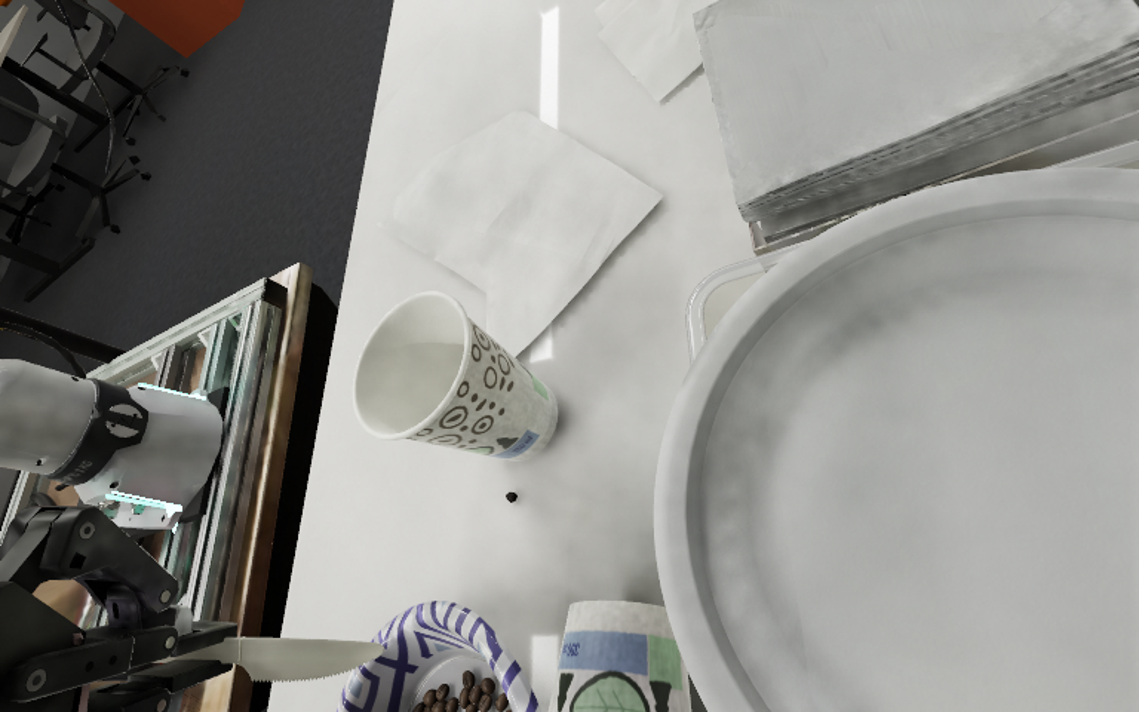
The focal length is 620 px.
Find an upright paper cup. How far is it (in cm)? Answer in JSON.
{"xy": [470, 402], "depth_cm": 34.5}
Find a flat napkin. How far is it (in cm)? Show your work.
Position in the image: (556, 195)
Edges: (460, 274), (577, 142)
Size in pixels = sqrt((577 - 460)**2 + (274 - 142)**2) = 176 px
Real size ~ 14.6 cm
Depth = focal length * real size / size in pixels = 620 * 14.6 / 176 = 51.4 cm
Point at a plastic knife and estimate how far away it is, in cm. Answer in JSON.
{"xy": [303, 660], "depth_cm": 27.7}
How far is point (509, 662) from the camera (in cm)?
33.1
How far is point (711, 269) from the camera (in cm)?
40.8
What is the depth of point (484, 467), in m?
0.445
